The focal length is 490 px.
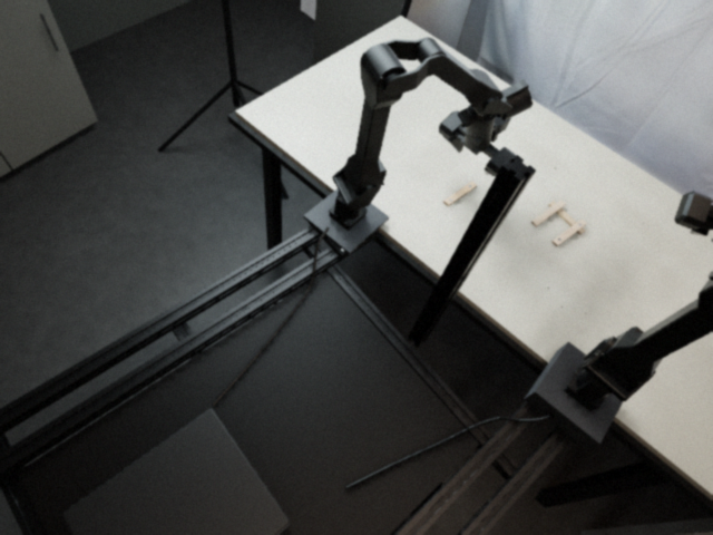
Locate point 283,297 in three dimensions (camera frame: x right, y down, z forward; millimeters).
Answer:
(-157, 64, 1053)

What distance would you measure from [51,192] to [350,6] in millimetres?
1403

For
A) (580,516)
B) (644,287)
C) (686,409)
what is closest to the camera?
(686,409)

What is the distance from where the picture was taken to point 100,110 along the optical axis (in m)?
2.222

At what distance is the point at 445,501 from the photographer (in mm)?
865

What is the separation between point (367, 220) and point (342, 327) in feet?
0.842

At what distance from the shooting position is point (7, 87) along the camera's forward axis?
173.8 cm

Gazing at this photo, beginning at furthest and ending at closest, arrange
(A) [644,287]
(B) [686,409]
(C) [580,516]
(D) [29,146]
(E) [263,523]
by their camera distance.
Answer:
(D) [29,146] → (C) [580,516] → (A) [644,287] → (B) [686,409] → (E) [263,523]

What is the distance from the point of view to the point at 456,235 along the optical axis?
1.164 meters

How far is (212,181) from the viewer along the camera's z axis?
6.879ft

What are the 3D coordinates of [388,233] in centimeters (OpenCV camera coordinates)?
(7.4, -7.9, 114.2)

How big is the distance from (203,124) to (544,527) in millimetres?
2100

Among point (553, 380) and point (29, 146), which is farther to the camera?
point (29, 146)

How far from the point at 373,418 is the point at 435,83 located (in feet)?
3.261

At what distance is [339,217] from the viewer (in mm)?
1084

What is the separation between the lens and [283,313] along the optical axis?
1030 mm

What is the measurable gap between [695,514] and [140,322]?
2004 millimetres

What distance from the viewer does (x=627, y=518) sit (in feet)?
5.253

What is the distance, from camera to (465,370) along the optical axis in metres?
1.796

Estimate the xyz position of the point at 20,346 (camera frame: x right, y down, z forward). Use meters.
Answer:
(-1.129, 0.264, 1.643)

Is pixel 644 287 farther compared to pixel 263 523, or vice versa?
pixel 644 287

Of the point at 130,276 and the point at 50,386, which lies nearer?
the point at 50,386

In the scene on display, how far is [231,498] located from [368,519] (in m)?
0.242
